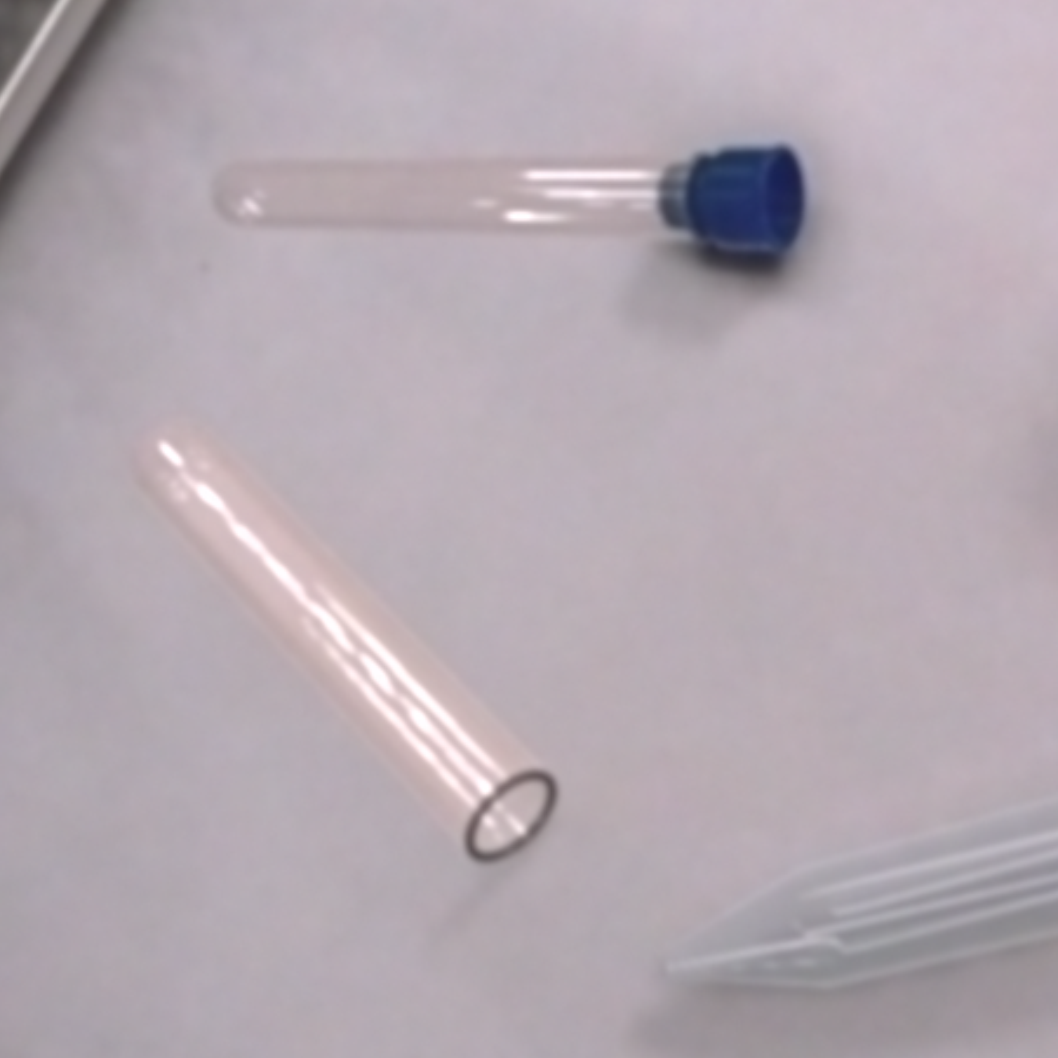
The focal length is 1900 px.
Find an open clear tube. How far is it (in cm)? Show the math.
Position in the image: (179, 459)
Endpoints: (303, 669), (376, 597)
Size in the image = √((376 − 303)² + (669 − 597)²) = 103 px
True size ≈ 1.5 cm
Distance = focal length × true size / size in the image = 1900 × 1.5 / 103 = 27.7 cm
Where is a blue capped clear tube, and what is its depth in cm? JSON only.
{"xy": [485, 189], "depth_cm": 30.3}
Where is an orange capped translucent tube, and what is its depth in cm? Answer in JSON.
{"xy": [955, 882], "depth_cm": 22.3}
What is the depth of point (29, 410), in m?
0.34
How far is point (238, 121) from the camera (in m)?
0.35
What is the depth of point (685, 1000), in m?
0.25
